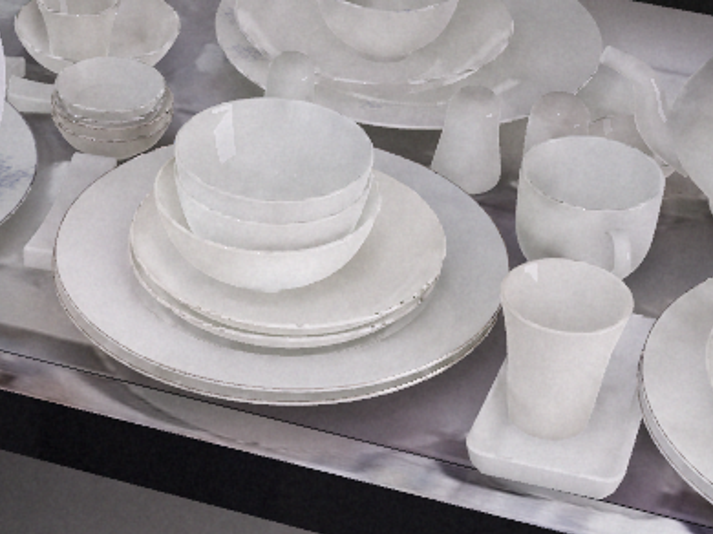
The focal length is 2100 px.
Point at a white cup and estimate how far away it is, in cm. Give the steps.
Pixel: (595, 181)
Edge pixels: (517, 189), (658, 217)
Size in the image = sqrt((658 - 517)^2 + (217 - 189)^2) = 144 px
True size ≈ 8.4 cm
Depth = focal length * true size / size in the image = 2100 * 8.4 / 144 = 122.5 cm
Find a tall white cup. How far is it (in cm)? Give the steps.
Pixel: (587, 311)
Edge pixels: (515, 425), (581, 261)
Size in the image = sqrt((581 - 515)^2 + (425 - 261)^2) = 177 px
True size ≈ 9.8 cm
Depth = focal length * true size / size in the image = 2100 * 9.8 / 177 = 116.3 cm
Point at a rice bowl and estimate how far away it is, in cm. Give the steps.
Pixel: (300, 181)
Edge pixels: (175, 160), (372, 160)
Size in the image = 372 - 175 = 197 px
True size ≈ 11.3 cm
Depth = focal length * true size / size in the image = 2100 * 11.3 / 197 = 120.5 cm
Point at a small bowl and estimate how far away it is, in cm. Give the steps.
Pixel: (83, 86)
Edge pixels: (55, 88), (164, 88)
Size in the image = 164 - 55 = 109 px
True size ≈ 7.2 cm
Depth = focal length * true size / size in the image = 2100 * 7.2 / 109 = 138.7 cm
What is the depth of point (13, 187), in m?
1.32
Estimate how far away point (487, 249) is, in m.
1.26
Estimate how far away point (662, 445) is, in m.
1.13
